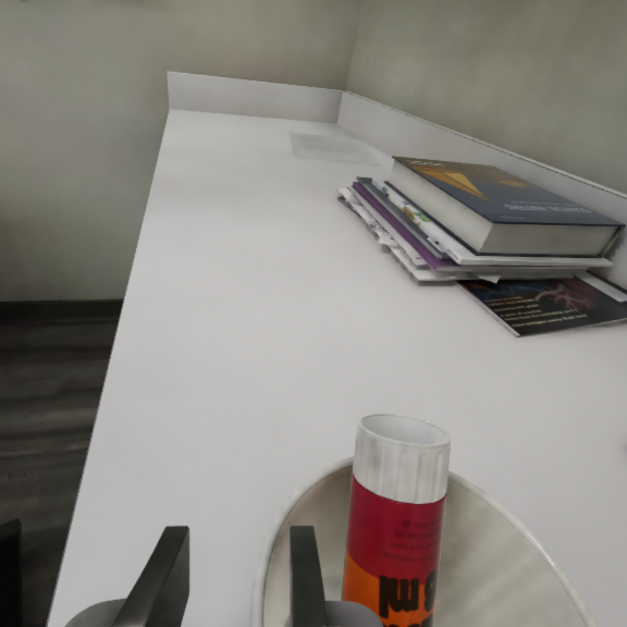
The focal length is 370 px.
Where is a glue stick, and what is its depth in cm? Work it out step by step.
Pixel: (402, 490)
Endpoints: (348, 516), (444, 525)
Apparent size = sqrt((444 - 348)**2 + (525 - 516)**2) = 96 px
Physical size ~ 2.8 cm
Distance = focal length * physical size / apparent size = 370 * 2.8 / 96 = 10.8 cm
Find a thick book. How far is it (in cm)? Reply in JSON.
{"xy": [484, 222], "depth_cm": 40.5}
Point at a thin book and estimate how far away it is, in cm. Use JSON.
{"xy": [430, 229], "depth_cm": 45.9}
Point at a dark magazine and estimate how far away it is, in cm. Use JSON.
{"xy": [530, 296], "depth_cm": 42.4}
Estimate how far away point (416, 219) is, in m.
0.489
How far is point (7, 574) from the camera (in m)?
0.749
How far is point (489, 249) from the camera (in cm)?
41.6
